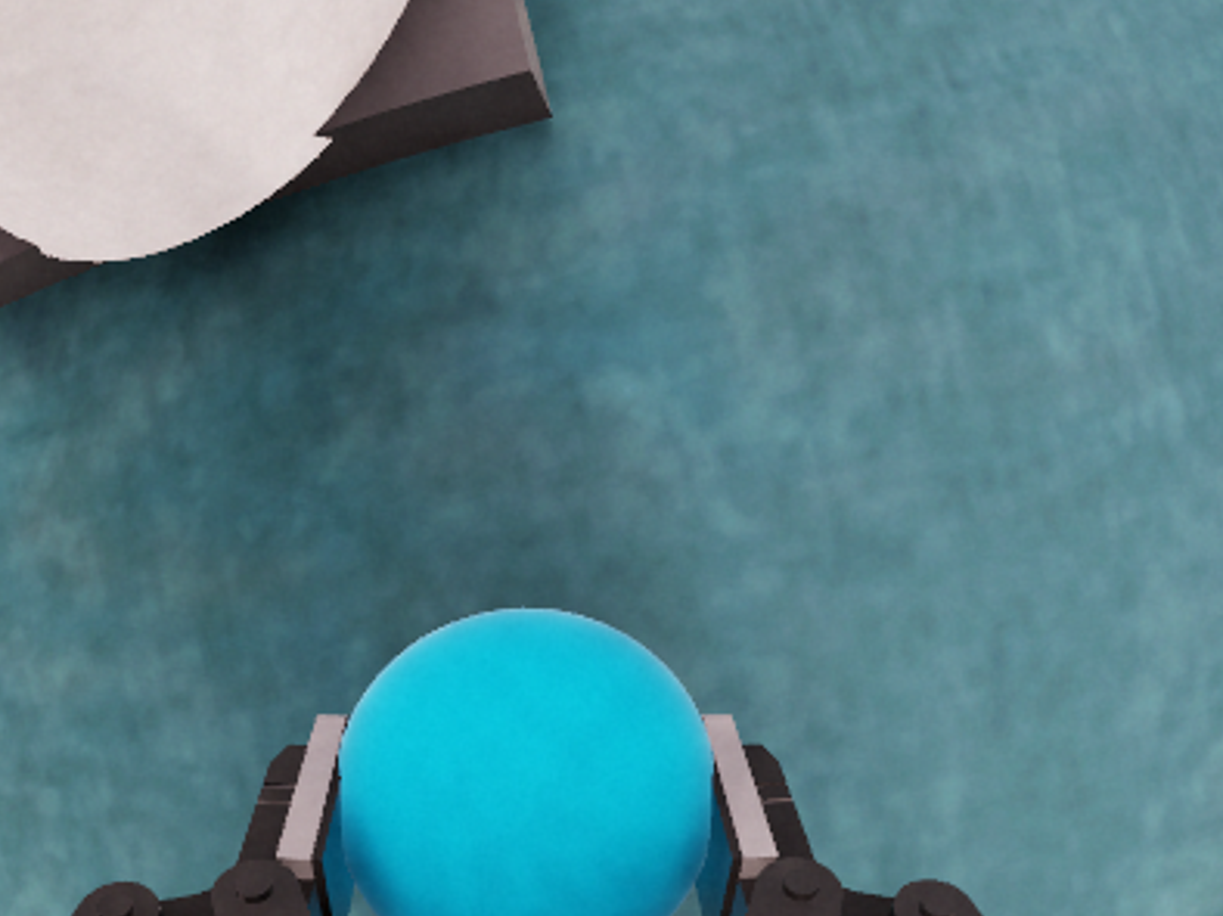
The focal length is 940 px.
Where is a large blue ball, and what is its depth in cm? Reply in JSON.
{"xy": [544, 799], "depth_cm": 12.0}
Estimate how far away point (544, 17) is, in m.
0.193
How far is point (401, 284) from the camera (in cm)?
20.3
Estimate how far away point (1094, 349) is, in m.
0.171
